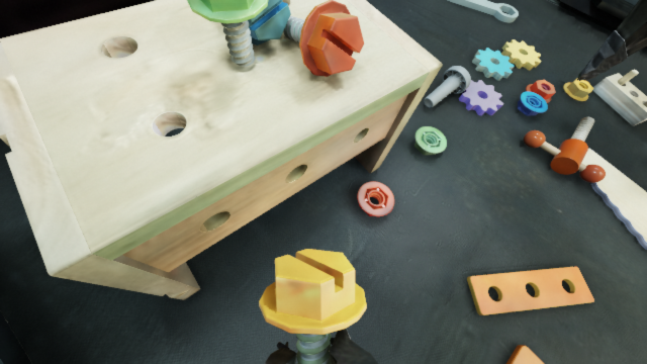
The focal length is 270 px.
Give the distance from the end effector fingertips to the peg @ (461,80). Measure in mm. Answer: about 334 millimetres
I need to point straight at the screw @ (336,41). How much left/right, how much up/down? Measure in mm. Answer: 9 millimetres right, 112 millimetres up
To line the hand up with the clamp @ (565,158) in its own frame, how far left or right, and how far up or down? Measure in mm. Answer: 260 millimetres right, 37 millimetres up
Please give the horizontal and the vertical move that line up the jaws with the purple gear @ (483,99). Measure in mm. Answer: 199 millimetres right, 102 millimetres up
